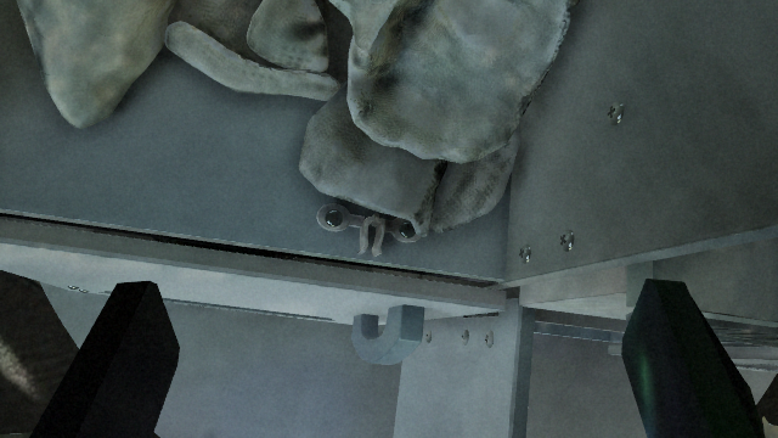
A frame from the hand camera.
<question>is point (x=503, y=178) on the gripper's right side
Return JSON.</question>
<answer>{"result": true}</answer>
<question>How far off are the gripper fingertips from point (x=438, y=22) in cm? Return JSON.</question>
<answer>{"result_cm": 14.3}</answer>
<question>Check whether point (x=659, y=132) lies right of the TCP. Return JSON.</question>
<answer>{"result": true}</answer>
